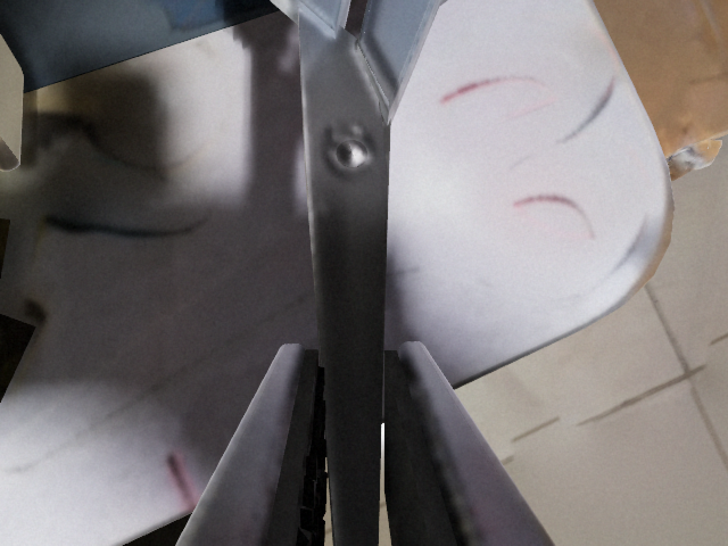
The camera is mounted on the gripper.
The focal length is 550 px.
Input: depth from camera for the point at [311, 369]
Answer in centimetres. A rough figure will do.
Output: 8
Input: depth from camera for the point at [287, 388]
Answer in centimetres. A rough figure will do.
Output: 7
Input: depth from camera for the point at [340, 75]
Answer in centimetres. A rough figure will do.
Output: 11
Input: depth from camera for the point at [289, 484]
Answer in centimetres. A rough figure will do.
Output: 5
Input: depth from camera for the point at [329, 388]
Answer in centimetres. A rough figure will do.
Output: 9
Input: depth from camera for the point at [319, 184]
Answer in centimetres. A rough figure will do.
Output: 10
